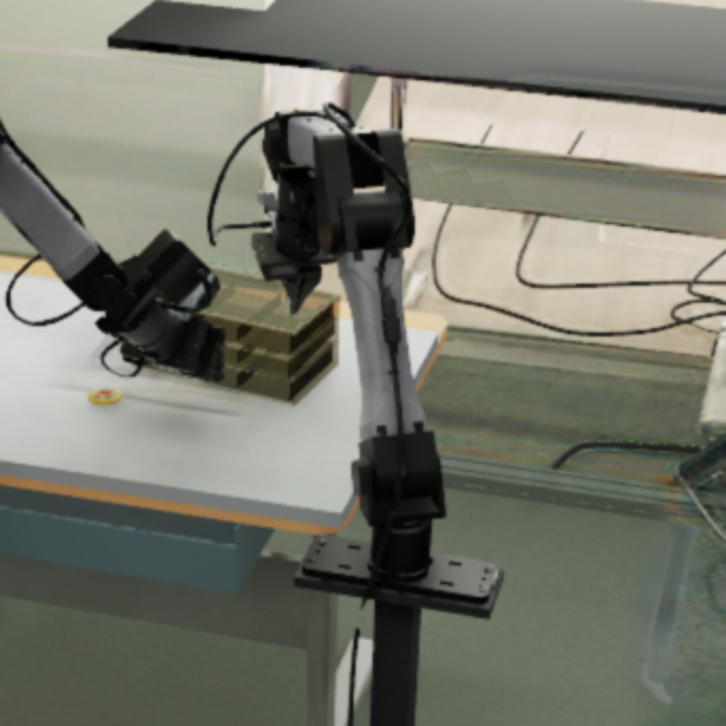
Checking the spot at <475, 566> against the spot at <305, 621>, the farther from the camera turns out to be the spot at <305, 621>.
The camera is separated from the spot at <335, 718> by 2.74 m.
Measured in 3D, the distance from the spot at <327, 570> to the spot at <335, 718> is 0.78 m.
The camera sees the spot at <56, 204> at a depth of 2.09 m.
